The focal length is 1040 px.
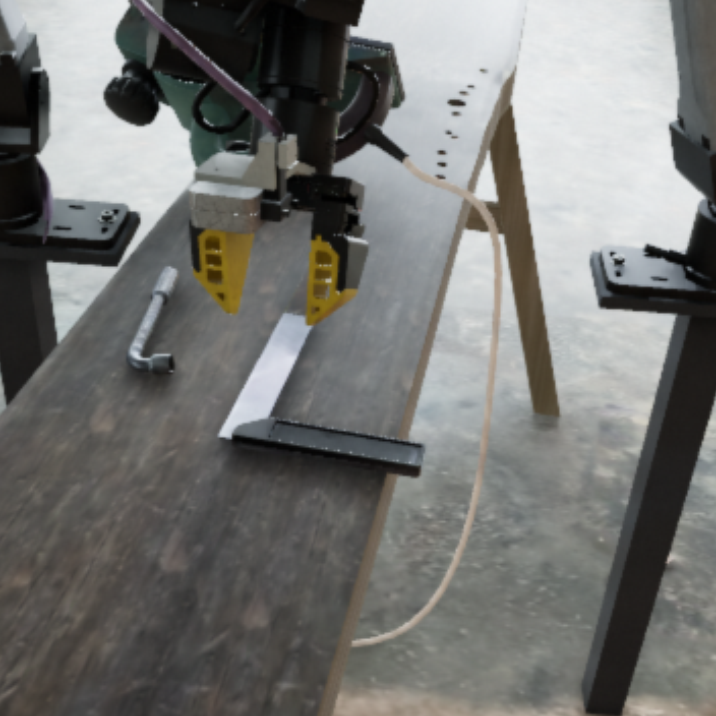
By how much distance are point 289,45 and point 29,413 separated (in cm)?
29.9

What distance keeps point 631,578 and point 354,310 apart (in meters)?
0.460

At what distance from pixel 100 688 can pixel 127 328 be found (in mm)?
332

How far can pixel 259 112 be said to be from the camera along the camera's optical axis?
23.53 inches

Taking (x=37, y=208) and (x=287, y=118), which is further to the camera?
(x=37, y=208)

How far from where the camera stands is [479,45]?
1404mm

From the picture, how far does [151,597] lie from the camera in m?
0.582

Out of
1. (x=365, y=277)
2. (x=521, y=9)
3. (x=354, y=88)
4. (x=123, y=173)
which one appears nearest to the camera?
(x=365, y=277)

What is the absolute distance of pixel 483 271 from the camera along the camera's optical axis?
86.10 inches

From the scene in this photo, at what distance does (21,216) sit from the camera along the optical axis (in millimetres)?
891

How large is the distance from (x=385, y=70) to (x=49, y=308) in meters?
0.385

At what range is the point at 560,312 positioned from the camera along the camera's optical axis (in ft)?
6.746

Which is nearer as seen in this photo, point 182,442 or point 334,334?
point 182,442

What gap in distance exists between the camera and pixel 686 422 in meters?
0.957

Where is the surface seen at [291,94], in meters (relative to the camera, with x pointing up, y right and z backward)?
(0.171, -0.043, -0.680)

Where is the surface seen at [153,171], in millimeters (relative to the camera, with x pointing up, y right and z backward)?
(451, -495, -2551)

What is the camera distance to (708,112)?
76.8 cm

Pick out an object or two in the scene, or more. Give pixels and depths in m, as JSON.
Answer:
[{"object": "try square", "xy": [330, 446], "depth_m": 0.682}]
